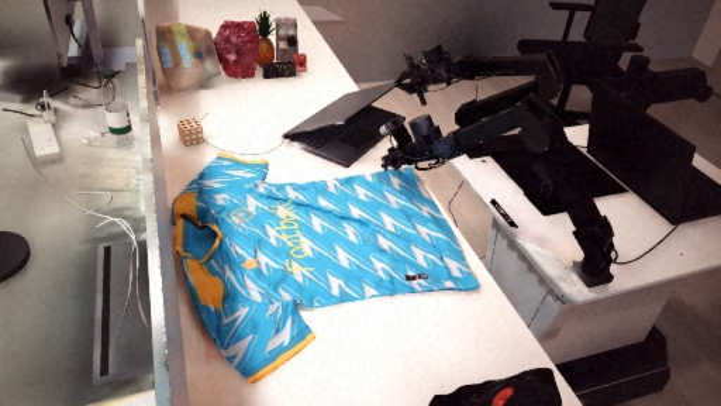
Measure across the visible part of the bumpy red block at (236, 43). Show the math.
True span ≈ 20.4 cm
Opposite edges: (236, 21), (236, 78)
Apparent span = 78 - 21 = 57 px
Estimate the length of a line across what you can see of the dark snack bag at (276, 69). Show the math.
True span ≈ 12.1 cm
Opposite edges: (263, 71), (296, 68)
Apparent span = sqrt((296 - 263)^2 + (71 - 68)^2) = 33 px
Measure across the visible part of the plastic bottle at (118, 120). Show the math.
True span ≈ 20.0 cm
Opposite edges: (110, 79), (124, 146)
Apparent span = sqrt((124 - 110)^2 + (146 - 79)^2) = 68 px
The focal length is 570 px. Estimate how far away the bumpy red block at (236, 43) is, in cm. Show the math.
Distance = focal length * true span / apparent span = 570 * 20.4 / 57 = 204.0 cm
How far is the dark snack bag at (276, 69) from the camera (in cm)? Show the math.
Distance = focal length * true span / apparent span = 570 * 12.1 / 33 = 209.0 cm
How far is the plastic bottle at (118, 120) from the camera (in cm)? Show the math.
Distance = focal length * true span / apparent span = 570 * 20.0 / 68 = 167.6 cm
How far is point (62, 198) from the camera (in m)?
1.44
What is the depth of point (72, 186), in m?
1.48
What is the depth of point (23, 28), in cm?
227.5
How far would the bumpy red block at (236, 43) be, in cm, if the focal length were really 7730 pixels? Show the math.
Distance = focal length * true span / apparent span = 7730 * 20.4 / 57 = 2766.5 cm
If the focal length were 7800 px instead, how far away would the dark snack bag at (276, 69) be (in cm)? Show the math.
Distance = focal length * true span / apparent span = 7800 * 12.1 / 33 = 2860.0 cm
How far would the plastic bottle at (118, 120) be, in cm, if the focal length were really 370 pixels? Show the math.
Distance = focal length * true span / apparent span = 370 * 20.0 / 68 = 108.8 cm
